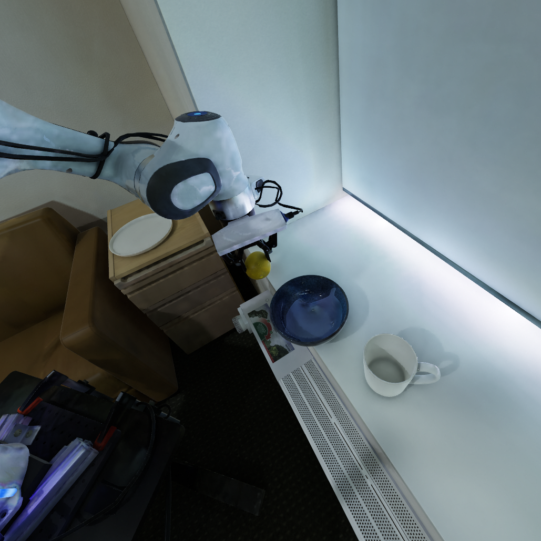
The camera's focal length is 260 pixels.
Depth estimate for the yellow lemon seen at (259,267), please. around 62.0cm
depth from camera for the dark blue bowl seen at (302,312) around 67.1cm
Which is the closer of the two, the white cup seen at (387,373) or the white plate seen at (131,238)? the white cup
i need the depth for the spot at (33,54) around 105.5cm
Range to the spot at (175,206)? around 38.6cm
